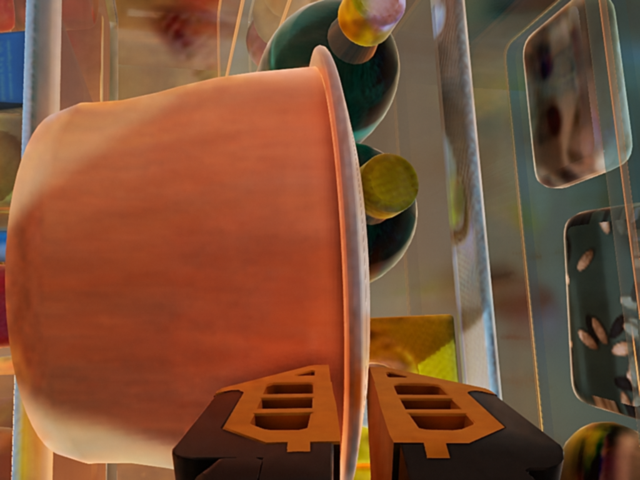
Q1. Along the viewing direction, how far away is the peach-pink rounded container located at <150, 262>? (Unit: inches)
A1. The camera sees the peach-pink rounded container located at <150, 262> at a depth of 6.3 inches.

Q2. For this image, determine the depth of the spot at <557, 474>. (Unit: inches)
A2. Looking through the camera, the spot at <557, 474> is about 3.5 inches away.

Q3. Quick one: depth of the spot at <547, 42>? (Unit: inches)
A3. From the lens, the spot at <547, 42> is about 18.7 inches away.

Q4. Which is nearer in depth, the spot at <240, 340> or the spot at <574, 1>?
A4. Between the spot at <240, 340> and the spot at <574, 1>, the one closer to the camera is the spot at <240, 340>.

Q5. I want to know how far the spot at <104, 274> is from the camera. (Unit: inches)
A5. Measured from the camera, the spot at <104, 274> is 6.4 inches away.

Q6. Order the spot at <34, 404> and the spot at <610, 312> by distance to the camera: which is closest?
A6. Measured from the camera, the closer of the spot at <34, 404> and the spot at <610, 312> is the spot at <34, 404>.

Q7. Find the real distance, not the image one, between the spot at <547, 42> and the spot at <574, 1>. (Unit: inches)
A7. A straight line from the spot at <547, 42> to the spot at <574, 1> would be 1.5 inches long.

